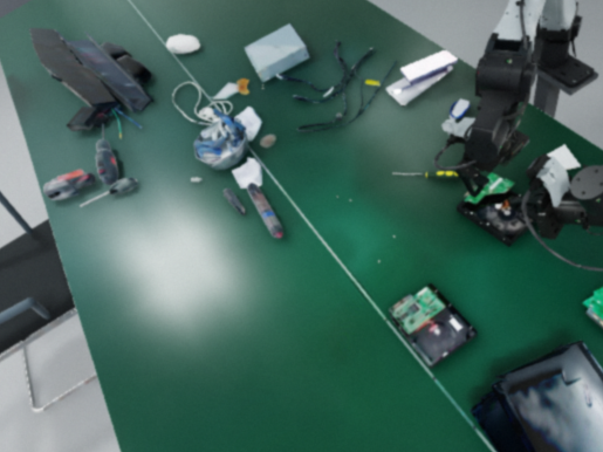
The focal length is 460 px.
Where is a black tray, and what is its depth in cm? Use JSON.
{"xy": [566, 398], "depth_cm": 71.0}
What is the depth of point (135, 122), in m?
1.445
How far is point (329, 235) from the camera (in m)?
1.065
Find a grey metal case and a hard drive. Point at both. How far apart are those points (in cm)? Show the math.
Grey metal case: pixel (269, 55), depth ≈ 138.8 cm
Hard drive: pixel (484, 213), depth ≈ 96.5 cm
Difference across the image ≈ 75.3 cm
Depth difference = 138.8 - 96.5 = 42.3 cm
Total distance = sqrt(difference across the image^2 + depth difference^2) = sqrt(75.3^2 + 42.3^2) = 86.4 cm
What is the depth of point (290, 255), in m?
1.065
